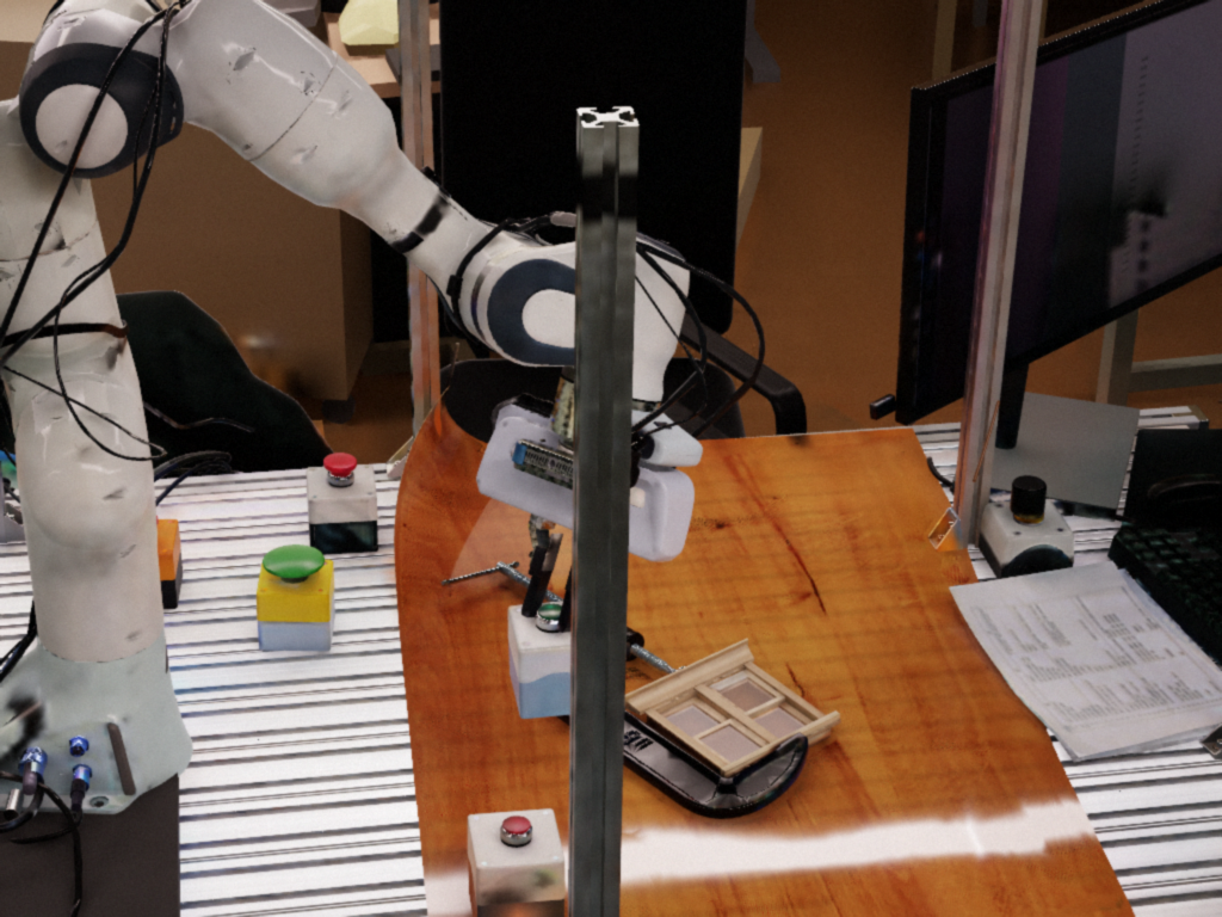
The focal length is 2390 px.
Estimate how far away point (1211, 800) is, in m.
2.186
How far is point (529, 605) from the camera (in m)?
2.051
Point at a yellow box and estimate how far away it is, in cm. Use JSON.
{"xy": [307, 580], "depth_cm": 236.1}
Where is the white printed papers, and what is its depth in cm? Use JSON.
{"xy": [1100, 684], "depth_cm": 233.3}
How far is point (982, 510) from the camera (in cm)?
254.2
